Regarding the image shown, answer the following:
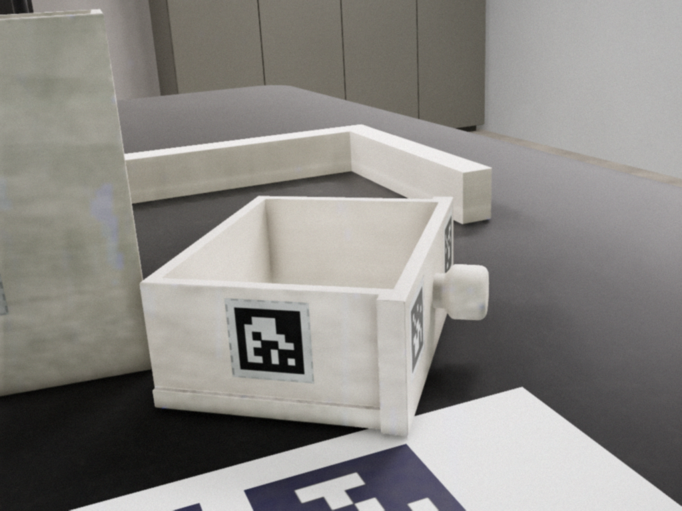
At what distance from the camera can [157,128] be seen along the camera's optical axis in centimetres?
76.0

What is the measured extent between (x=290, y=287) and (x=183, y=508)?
0.217 ft

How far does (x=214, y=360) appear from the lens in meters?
0.233

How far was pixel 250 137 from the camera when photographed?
2.248ft

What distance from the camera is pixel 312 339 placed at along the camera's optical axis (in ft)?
0.727

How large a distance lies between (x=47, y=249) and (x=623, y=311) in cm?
21.1

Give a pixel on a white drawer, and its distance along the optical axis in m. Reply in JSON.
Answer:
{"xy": [238, 321], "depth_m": 0.226}

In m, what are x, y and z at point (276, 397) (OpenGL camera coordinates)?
(-0.020, -0.043, -0.231)

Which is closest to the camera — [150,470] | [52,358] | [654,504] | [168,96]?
[654,504]

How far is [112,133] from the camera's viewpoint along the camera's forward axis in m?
0.241

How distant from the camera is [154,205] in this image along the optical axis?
48.1cm

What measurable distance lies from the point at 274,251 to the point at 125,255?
0.083 metres

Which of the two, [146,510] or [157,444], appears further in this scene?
[157,444]

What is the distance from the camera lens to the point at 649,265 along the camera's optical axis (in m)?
0.340

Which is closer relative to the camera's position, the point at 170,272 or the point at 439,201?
the point at 170,272

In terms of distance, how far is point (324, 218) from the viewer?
314mm

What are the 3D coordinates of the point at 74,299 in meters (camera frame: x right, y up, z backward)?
(-0.088, -0.014, -0.253)

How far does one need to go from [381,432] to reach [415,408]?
1.6cm
